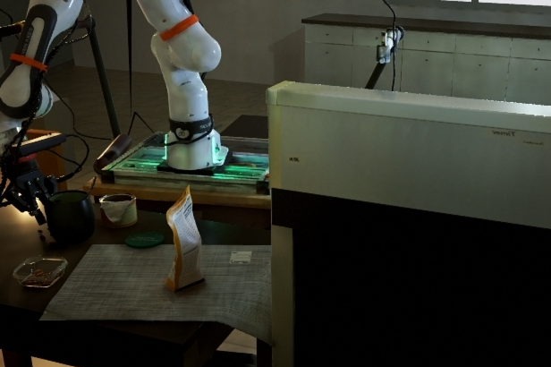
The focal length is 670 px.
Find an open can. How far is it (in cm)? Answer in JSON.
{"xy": [114, 209], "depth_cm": 160.1}
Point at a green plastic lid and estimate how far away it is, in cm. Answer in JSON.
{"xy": [135, 240], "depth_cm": 154.9}
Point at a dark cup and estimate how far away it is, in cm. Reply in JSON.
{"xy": [73, 221], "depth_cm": 149.1}
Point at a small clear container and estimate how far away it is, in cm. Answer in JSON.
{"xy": [40, 281], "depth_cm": 133.2}
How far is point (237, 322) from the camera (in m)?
1.269
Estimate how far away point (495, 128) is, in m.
1.008
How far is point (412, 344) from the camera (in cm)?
119.6
